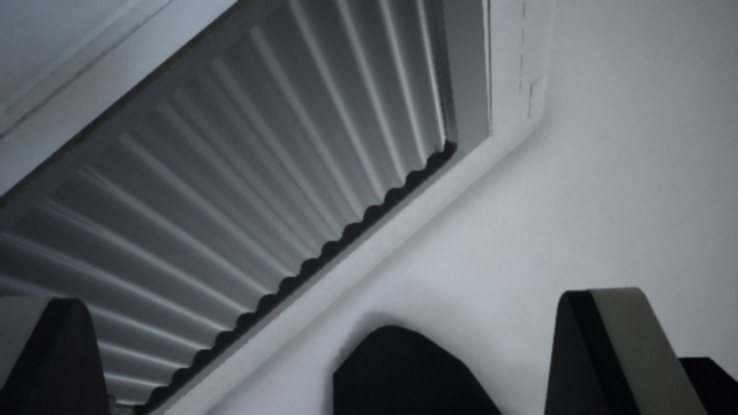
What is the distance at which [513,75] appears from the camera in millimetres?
335

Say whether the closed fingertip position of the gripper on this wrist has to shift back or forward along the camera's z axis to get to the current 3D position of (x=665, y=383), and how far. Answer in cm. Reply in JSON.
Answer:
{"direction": "back", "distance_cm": 2.0}

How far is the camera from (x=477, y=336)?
404 millimetres

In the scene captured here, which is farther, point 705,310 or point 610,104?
point 610,104

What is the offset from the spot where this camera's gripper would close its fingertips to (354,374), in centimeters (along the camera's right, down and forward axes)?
(-0.3, 6.2, 31.4)

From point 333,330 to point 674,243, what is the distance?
16.1 cm

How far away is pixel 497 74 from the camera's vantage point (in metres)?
0.321

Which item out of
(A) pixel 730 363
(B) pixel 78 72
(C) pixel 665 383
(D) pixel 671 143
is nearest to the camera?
(C) pixel 665 383

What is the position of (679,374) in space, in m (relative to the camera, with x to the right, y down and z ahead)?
(0.023, 0.012, 0.066)

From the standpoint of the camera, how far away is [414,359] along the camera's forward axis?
1.281 feet

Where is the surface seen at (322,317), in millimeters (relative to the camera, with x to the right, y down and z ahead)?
(-22, 52, 417)

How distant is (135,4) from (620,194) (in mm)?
302

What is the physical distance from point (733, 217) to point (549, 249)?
0.084 metres

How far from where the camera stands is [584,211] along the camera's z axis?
41.1 centimetres

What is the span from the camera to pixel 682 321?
15.45 inches

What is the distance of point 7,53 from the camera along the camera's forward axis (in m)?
0.145

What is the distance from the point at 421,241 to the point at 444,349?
0.057m

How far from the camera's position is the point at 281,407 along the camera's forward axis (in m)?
0.408

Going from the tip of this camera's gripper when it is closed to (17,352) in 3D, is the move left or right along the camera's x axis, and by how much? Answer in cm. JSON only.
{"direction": "left", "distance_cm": 2.3}

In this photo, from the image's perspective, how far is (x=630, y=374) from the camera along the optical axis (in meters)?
0.066

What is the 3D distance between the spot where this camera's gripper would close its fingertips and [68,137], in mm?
109

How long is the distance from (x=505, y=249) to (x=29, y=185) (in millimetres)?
271

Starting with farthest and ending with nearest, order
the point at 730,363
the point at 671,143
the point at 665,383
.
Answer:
the point at 671,143 → the point at 730,363 → the point at 665,383

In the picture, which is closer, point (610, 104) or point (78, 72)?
point (78, 72)

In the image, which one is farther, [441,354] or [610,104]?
[610,104]

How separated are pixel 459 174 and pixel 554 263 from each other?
0.063 meters

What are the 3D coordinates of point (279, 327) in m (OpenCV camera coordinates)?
(-0.039, 0.053, 0.386)
